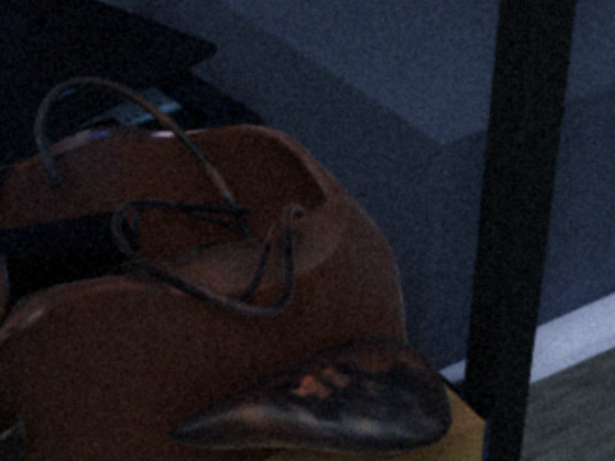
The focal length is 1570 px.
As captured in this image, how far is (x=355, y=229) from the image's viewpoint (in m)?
0.733

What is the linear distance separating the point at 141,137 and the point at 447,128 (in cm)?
32.5

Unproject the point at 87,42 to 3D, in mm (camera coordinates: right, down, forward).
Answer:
(-152, -130, 1086)

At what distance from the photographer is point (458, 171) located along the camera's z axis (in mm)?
1066

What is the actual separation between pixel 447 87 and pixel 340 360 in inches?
17.66

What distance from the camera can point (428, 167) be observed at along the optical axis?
1.067m

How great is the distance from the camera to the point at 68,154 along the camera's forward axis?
779mm

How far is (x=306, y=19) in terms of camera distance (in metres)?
1.200

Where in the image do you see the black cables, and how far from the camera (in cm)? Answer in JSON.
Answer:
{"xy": [164, 272], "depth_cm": 66.6}

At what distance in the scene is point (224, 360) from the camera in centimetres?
69.7

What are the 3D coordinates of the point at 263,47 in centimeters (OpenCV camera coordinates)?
(-3.4, -13.9, 119.9)

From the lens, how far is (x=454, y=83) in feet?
3.662

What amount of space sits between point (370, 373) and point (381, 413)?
2.4 cm

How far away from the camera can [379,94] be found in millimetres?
1100

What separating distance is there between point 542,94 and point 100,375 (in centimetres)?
41.6
